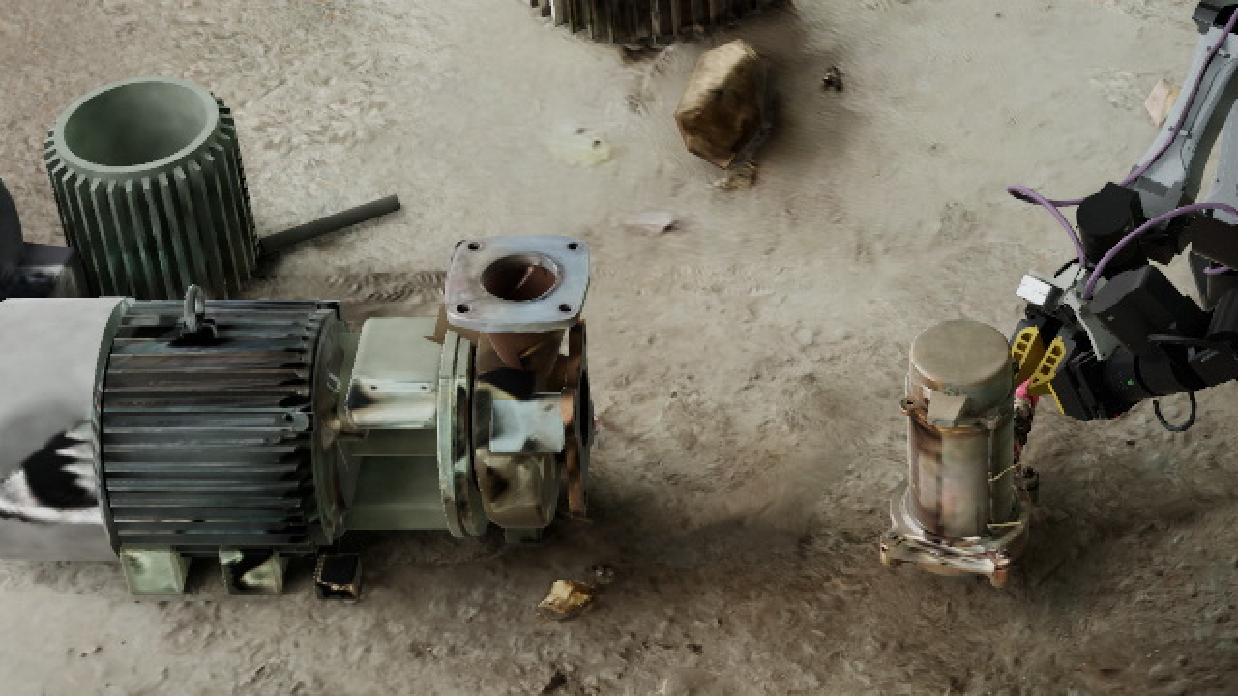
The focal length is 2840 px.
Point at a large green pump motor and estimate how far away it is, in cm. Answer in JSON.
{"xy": [136, 449], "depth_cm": 300.4}
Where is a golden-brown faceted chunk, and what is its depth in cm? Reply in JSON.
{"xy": [726, 113], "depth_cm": 366.9}
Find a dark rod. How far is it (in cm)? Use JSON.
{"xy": [372, 213], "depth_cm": 360.2}
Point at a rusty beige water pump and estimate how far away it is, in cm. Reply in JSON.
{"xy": [958, 383], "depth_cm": 284.9}
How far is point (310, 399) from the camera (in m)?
2.999
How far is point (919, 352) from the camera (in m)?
2.887
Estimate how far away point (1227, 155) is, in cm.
318.6
